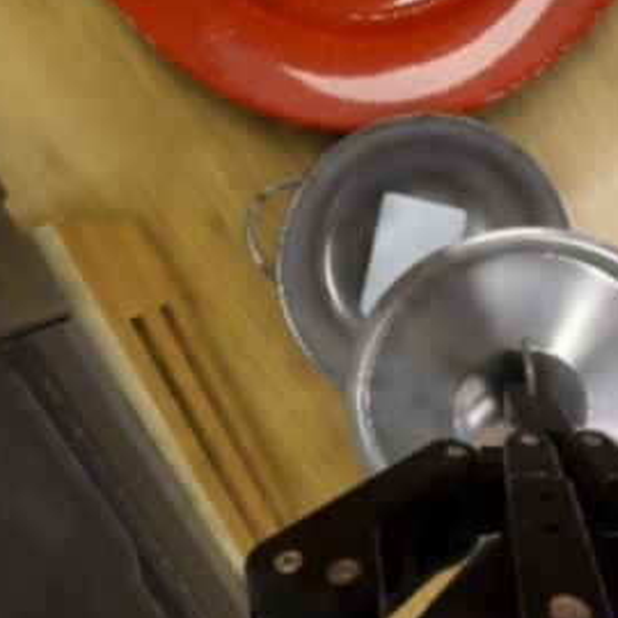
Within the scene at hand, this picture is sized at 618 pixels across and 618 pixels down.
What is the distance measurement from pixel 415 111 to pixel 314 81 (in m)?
0.04

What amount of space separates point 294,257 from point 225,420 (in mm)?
102

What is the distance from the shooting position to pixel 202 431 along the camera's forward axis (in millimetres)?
256

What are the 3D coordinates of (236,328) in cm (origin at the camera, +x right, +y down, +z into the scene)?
(-3.5, 1.2, 28.7)

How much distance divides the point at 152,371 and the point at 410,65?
6.75 inches

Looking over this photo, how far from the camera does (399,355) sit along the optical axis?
6.79 inches

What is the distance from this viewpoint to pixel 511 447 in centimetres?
11.2

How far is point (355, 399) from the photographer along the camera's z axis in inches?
7.04

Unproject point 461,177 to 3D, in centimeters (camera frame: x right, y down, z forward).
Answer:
(7.4, -6.2, 24.4)

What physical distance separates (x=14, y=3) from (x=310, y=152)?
144mm

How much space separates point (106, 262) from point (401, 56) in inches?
6.02

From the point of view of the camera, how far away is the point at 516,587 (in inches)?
2.91

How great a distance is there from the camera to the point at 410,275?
16.4cm

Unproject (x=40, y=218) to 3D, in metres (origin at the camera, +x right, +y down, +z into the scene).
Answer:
(-0.129, -0.042, 0.297)

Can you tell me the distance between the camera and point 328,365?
22.5 centimetres

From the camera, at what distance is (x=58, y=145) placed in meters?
0.29

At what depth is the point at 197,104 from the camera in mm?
267
